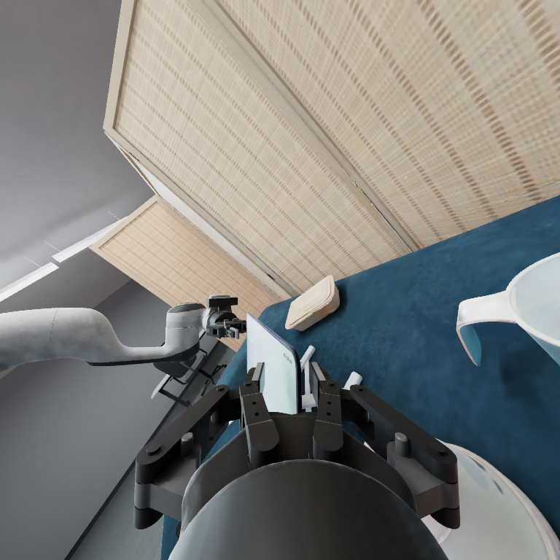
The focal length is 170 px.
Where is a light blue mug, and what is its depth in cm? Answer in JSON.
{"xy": [520, 300], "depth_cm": 12.2}
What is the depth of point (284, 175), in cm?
59.5
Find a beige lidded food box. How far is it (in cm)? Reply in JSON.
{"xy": [327, 308], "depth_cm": 42.9}
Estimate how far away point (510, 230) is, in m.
0.243
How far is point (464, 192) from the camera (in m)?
0.389
